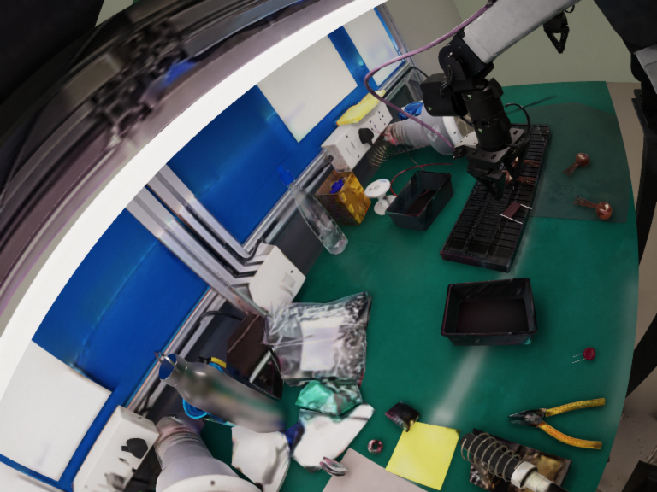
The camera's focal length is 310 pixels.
the black box at (493, 320) further than 300 millimeters from cam
a) No b) Yes

b)

What depth would a depth sensor at the camera report for the soldering iron stand at (494, 477)?
a) 138 millimeters b) 271 millimeters c) 70 millimeters d) 533 millimeters

b)

Is it the spot at (437, 205) or the spot at (298, 355) that's farther from the camera?
a) the spot at (298, 355) b) the spot at (437, 205)

b)

